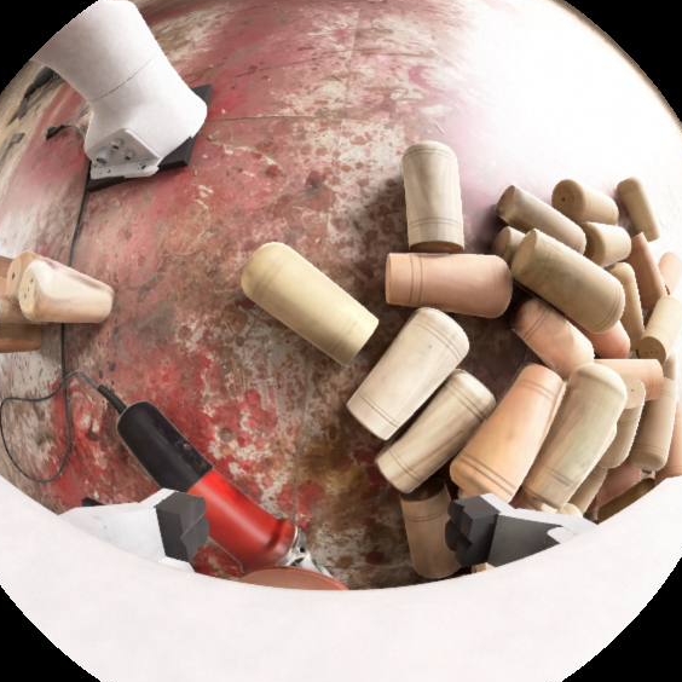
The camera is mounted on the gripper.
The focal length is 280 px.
Taking depth into account, the wooden leg at [567, 441] and the surface at [246, 161] are 46.4 centimeters apart.
A string stretched from the surface at [370, 398] to the surface at [236, 48] would measure 64.7 centimeters.
The surface at [246, 161] lies at roughly 30.3 centimeters from the camera.
The distance between the lens and the wooden leg at [567, 441] is 17.5 centimeters.
Depth-wise, of the surface at [370, 398] and the surface at [466, 102], the nearer is the surface at [370, 398].
The real-world distance between the surface at [377, 306] and the surface at [188, 467] is approximately 26.7 centimeters.
